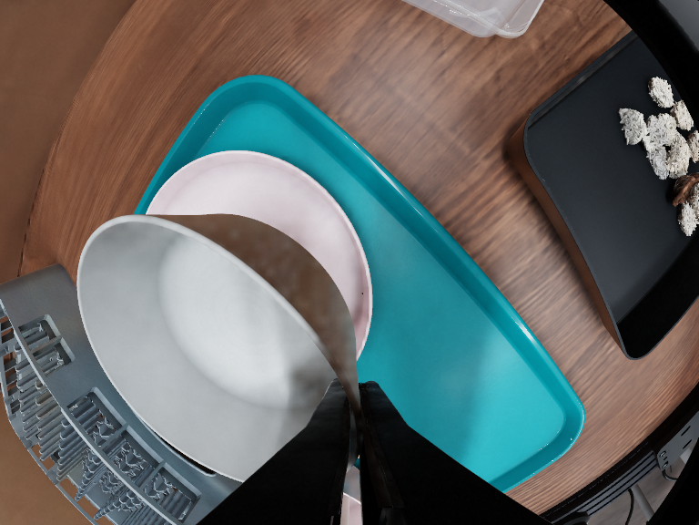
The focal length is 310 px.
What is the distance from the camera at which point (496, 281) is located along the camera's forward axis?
19.1cm

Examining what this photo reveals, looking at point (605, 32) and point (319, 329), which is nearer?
point (319, 329)

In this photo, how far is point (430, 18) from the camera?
0.522 feet

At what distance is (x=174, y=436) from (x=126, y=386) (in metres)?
0.03

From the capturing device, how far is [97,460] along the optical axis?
7.89 inches

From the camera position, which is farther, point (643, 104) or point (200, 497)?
point (200, 497)

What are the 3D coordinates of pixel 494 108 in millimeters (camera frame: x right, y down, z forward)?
(94, -100, 167)

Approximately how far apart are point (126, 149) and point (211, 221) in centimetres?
23.3

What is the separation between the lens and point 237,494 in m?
0.03

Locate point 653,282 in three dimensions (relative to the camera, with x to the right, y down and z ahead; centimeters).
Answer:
(24.8, 1.6, 16.4)

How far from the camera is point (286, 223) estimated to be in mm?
197

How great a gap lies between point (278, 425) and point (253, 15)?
272 millimetres

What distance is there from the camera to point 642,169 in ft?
0.49

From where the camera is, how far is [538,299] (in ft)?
0.62

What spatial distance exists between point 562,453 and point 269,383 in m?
0.26

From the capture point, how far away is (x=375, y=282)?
0.654 ft

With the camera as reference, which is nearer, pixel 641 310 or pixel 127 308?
pixel 127 308
